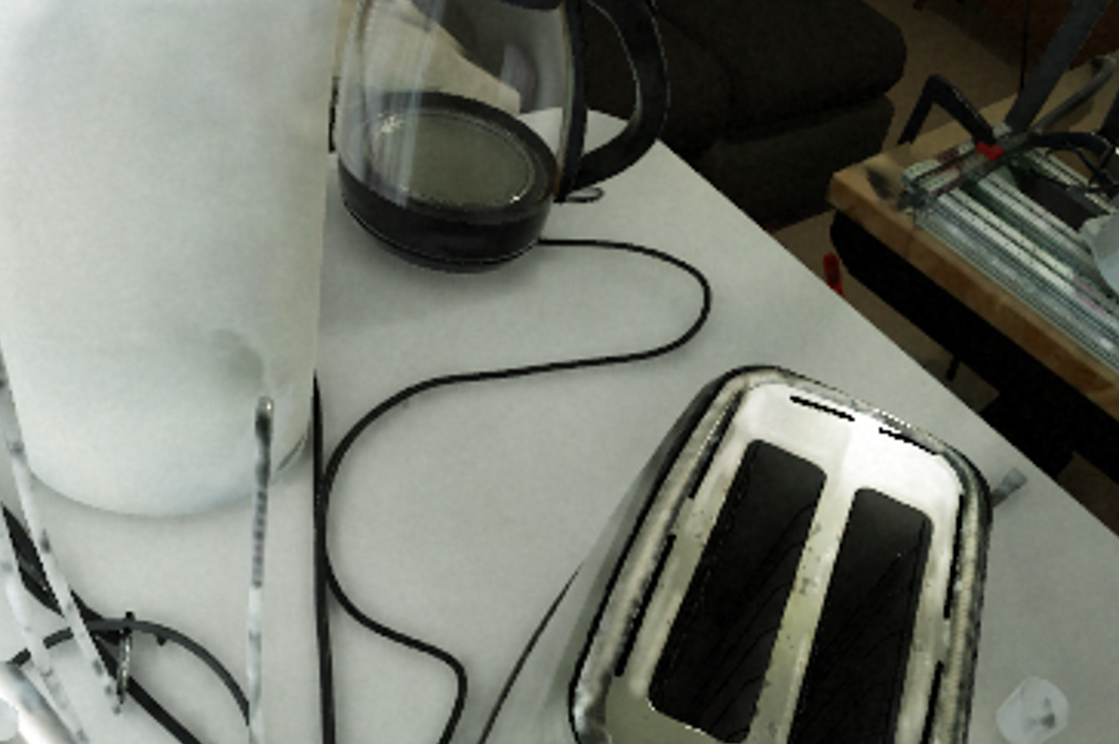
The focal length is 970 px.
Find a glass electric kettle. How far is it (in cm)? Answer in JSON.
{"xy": [481, 112], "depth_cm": 58.6}
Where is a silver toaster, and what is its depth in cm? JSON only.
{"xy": [773, 536], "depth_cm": 44.5}
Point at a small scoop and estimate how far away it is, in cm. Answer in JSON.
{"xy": [1031, 702], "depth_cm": 59.0}
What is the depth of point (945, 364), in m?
2.137
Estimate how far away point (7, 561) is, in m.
0.268
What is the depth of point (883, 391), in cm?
76.0
